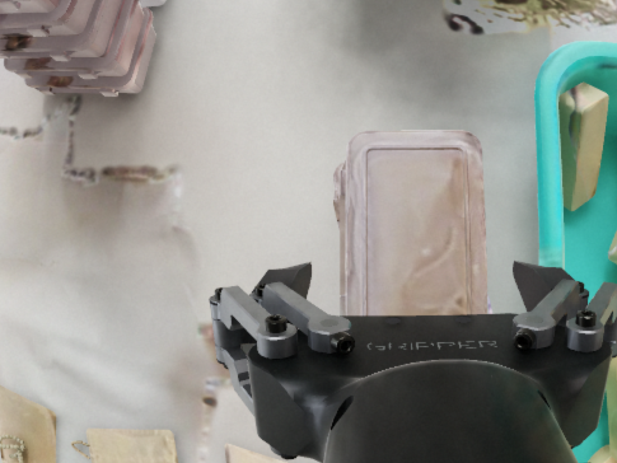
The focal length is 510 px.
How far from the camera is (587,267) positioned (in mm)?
304

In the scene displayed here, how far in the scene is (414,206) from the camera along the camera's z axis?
0.777ft

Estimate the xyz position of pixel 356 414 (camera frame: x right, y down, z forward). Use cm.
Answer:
(0.8, 3.3, 8.7)

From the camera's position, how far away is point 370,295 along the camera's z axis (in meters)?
0.236

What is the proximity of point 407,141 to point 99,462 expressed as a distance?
32.7cm

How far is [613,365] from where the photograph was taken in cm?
26.3

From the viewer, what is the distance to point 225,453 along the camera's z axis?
1.090ft

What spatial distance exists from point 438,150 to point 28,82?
330 millimetres

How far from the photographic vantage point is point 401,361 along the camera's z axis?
0.380 feet

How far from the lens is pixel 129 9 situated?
1.034 ft

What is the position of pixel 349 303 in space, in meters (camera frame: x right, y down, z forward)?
(0.019, 0.034, 0.237)

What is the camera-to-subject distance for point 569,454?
6.8 centimetres

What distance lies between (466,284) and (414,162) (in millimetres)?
64

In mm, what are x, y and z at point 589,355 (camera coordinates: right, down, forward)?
(67, 32, 107)

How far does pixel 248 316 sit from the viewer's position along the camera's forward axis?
0.132m

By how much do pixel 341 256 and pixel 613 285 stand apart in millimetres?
136
